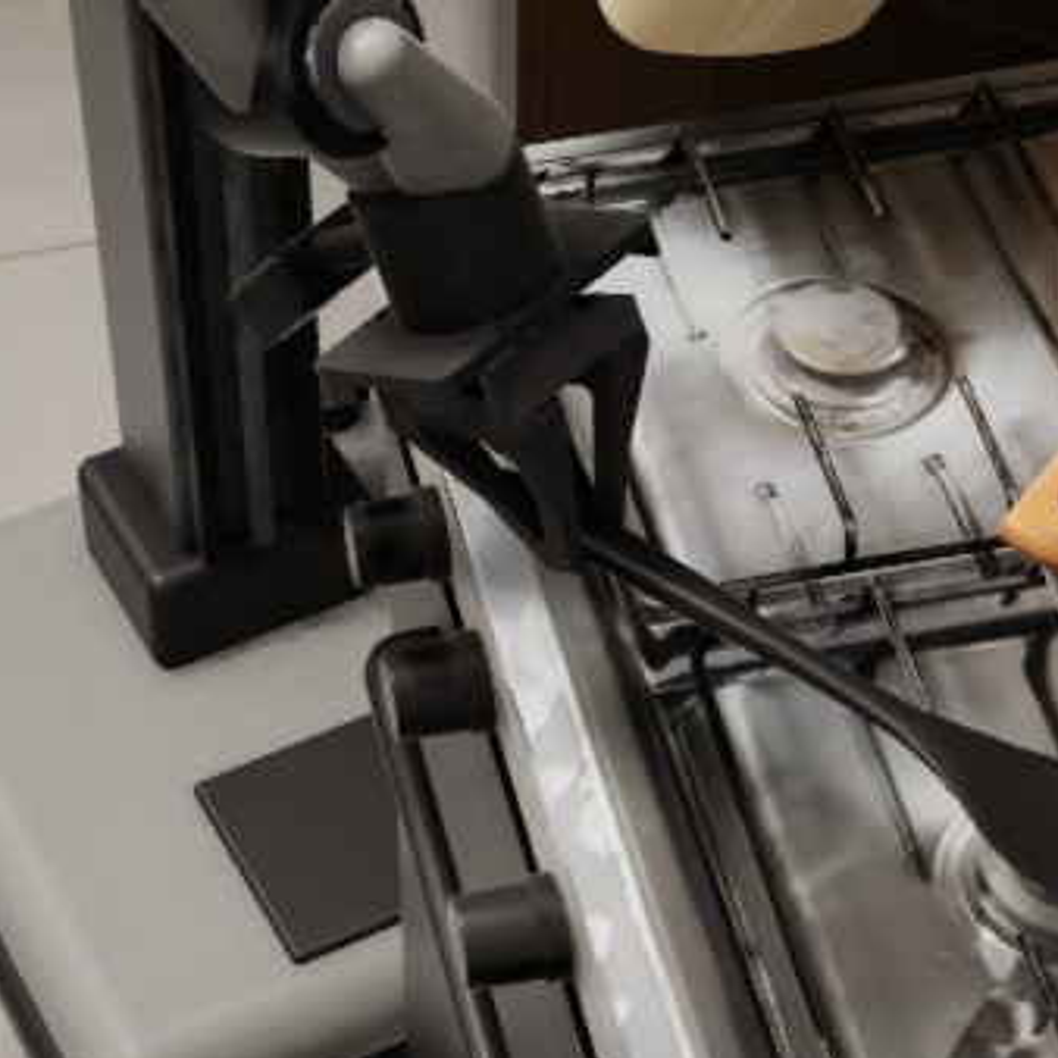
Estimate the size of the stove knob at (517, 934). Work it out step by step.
Actual span ≈ 4.1 cm
Opposite edges: (454, 950), (566, 922)
Span in the image = √((566 - 454)² + (950 - 922)²) = 115 px
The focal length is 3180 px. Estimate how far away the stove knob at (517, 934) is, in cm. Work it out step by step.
Depth = focal length · actual span / span in the image = 3180 · 4.1 / 115 = 113.4 cm
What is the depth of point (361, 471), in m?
2.143
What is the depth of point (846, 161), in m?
1.301
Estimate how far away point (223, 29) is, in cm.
91.5
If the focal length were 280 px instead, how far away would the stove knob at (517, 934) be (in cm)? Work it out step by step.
Depth = focal length · actual span / span in the image = 280 · 4.1 / 115 = 10.0 cm
